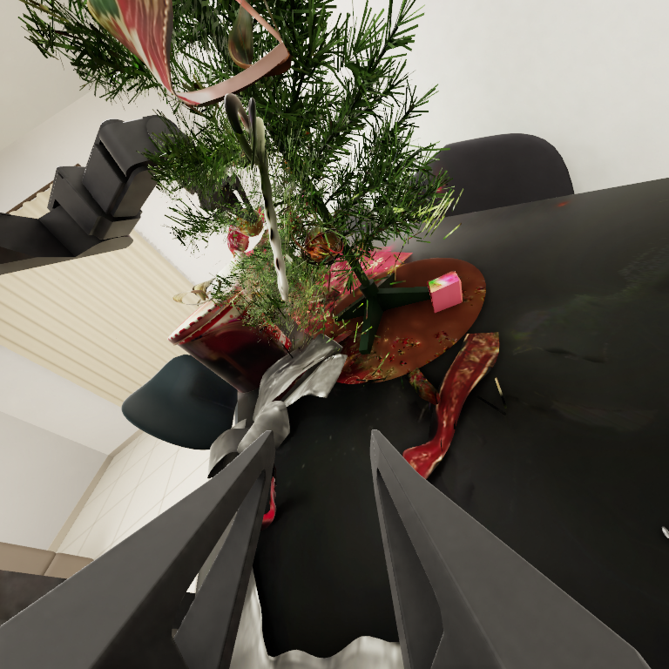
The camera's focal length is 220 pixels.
Along the camera's viewing axis, the patterned ribbon bow at (138, 30) is 10.9 centimeters out.
The actual distance between the round ornament at (320, 251) and the patterned ribbon bow at (138, 30) is close to 13.5 centimeters.
The estimated depth of the small pink gift box at (448, 295) from the camera is 27.9 centimeters.
Relative to the camera, the round ornament at (320, 251) sits at a depth of 17.0 centimeters.
In camera coordinates, point (659, 558) has a depth of 10.3 centimeters.
Relative to the camera, point (377, 614) sits at a depth of 14.0 centimeters.
